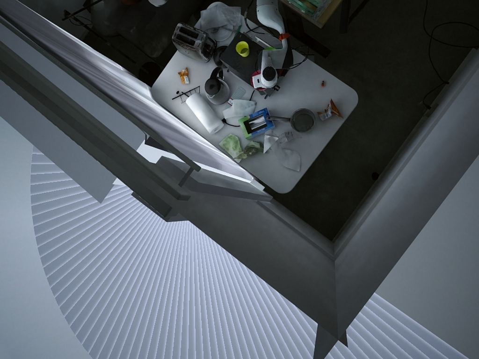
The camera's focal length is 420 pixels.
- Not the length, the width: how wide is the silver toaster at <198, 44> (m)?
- 0.29 metres
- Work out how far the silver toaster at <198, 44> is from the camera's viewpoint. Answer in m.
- 2.66 metres
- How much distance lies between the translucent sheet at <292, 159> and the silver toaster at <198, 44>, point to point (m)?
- 0.94 metres
